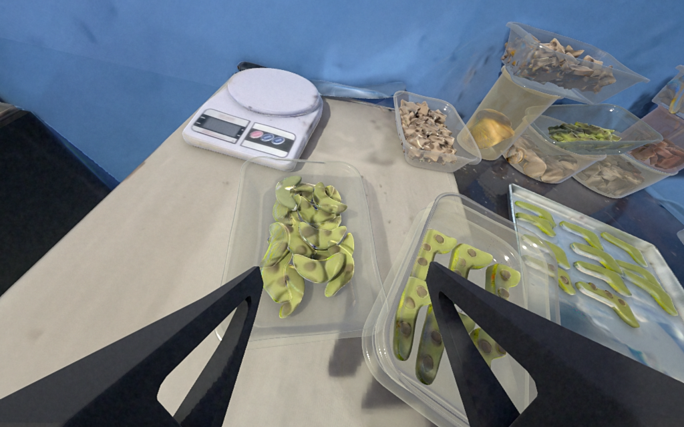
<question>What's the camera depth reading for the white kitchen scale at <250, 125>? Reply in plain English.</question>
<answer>11.8 inches or so.</answer>
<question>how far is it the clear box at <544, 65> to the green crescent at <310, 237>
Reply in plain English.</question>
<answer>15.7 inches or so.</answer>
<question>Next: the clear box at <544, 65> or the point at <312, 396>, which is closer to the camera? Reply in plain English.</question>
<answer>The point at <312, 396> is nearer the lens.</answer>
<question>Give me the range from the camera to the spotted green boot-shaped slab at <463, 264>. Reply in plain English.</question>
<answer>The spotted green boot-shaped slab at <463, 264> sits about 8.0 inches away.</answer>
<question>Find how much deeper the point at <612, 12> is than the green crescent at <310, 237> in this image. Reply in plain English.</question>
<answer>The point at <612, 12> is farther by 4.6 inches.</answer>
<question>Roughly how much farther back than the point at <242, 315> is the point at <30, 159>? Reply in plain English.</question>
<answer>About 17.0 inches.</answer>
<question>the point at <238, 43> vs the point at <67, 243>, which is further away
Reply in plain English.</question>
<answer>the point at <238, 43></answer>
